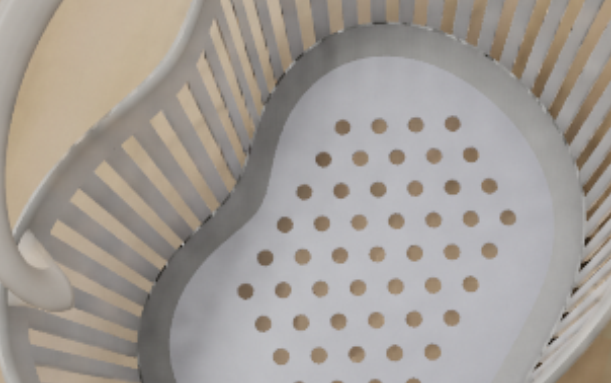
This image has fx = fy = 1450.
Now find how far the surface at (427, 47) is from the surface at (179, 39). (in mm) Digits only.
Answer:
108
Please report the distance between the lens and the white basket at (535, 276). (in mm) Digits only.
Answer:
350
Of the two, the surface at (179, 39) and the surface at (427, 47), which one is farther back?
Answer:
surface at (427, 47)
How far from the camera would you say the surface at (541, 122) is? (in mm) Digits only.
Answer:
356
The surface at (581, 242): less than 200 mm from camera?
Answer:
no
